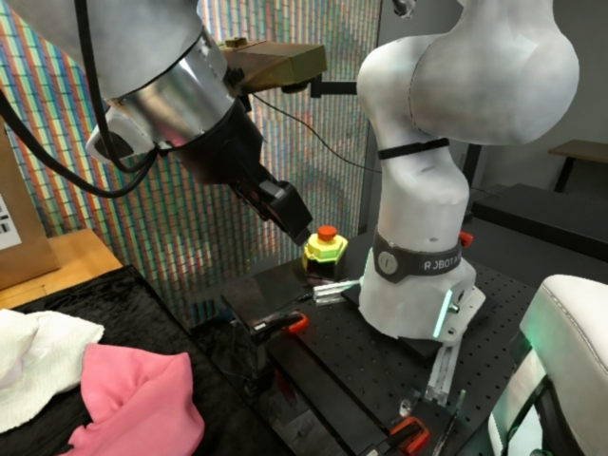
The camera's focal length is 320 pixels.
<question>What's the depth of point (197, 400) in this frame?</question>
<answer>41.6 centimeters</answer>
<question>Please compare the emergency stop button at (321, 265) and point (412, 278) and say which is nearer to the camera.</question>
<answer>point (412, 278)</answer>
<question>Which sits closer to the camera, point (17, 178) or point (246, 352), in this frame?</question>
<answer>point (17, 178)</answer>
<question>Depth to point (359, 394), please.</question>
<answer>41.8 centimeters</answer>
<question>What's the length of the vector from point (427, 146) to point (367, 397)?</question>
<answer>33.1 centimeters</answer>
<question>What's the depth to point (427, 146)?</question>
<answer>41.2 centimeters</answer>
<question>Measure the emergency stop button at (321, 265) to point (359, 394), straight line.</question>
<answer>25.0 centimeters</answer>
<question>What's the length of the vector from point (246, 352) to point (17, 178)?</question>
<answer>125.0 centimeters</answer>
